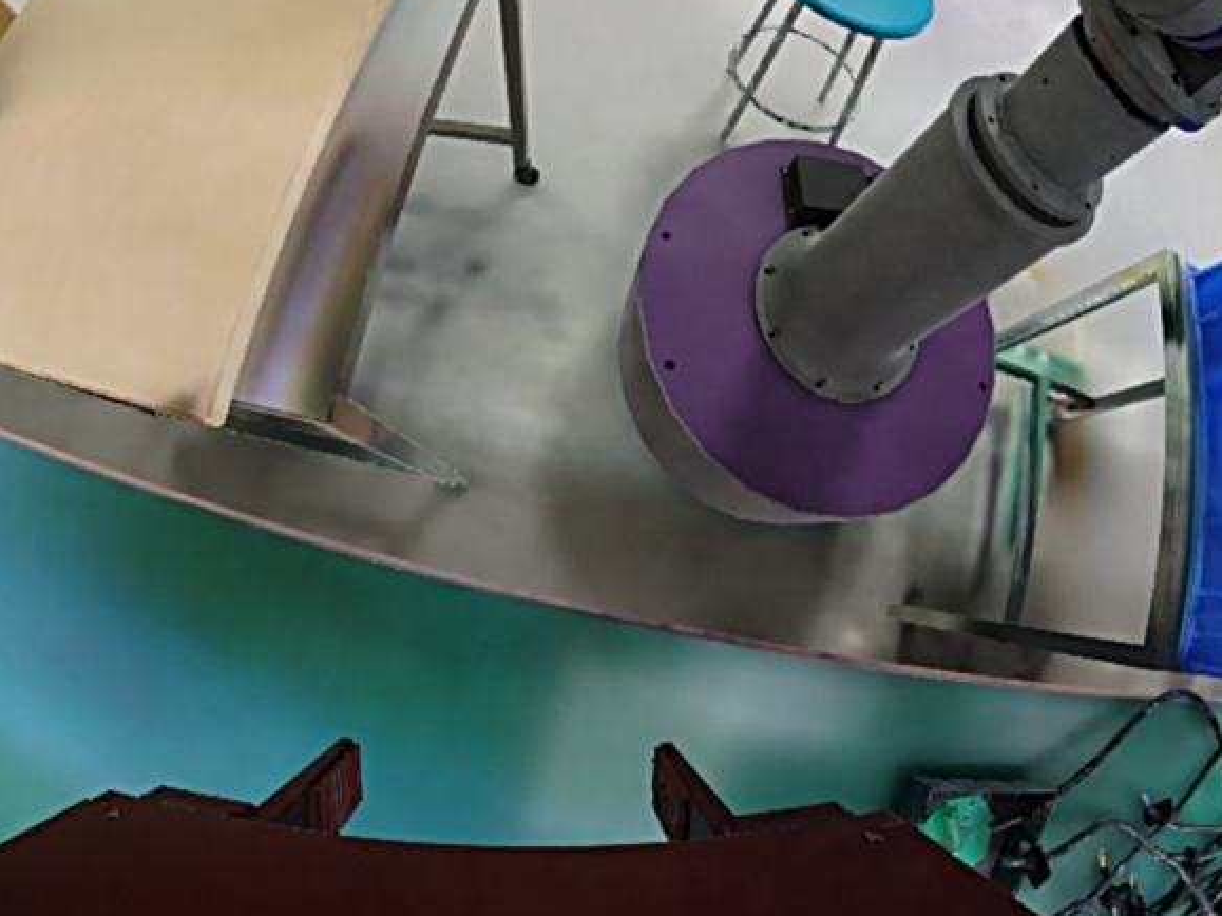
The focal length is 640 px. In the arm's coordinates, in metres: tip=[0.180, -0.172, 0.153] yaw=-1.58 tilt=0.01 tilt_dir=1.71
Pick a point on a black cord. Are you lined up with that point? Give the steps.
Black cord: pixel (1033, 815)
Spot straight below the gripper: (514, 718)
Offset right in the picture ≈ 0.251 m
Offset up in the picture ≈ -0.073 m
Picture right, in the arm's axes = (cos(yaw), sin(yaw)) = (cos(-1.58), sin(-1.58)) = (-0.009, -1.000)
Picture up, in the arm's axes = (-sin(yaw), cos(yaw)) = (1.000, -0.009)
Move = offset right × picture right + offset up × picture up = 0.251 × (-0.009, -1.000) + (-0.073) × (1.000, -0.009) = (-0.075, -0.250) m
New position = tip + move = (0.180, -0.172) + (-0.075, -0.250) = (0.105, -0.422) m
Length of the move = √((-0.075)² + (-0.250)²) = 0.261 m
Lined up (within 0.02 m)? 0.261 ≥ 0.02, so no
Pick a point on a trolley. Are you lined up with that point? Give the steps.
Trolley: pixel (319, 243)
Spot straight below the gripper: (514, 718)
Offset right in the picture ≈ -0.159 m
Offset up in the picture ≈ 0.294 m
Picture right, in the arm's axes = (cos(yaw), sin(yaw)) = (cos(-1.58), sin(-1.58)) = (-0.009, -1.000)
Picture up, in the arm's axes = (-sin(yaw), cos(yaw)) = (1.000, -0.009)
Move = offset right × picture right + offset up × picture up = -0.159 × (-0.009, -1.000) + 0.294 × (1.000, -0.009) = (0.295, 0.156) m
New position = tip + move = (0.180, -0.172) + (0.295, 0.156) = (0.475, -0.016) m
Length of the move = √(0.295² + 0.156²) = 0.334 m
Lined up (within 0.02 m)? 0.334 ≥ 0.02, so no
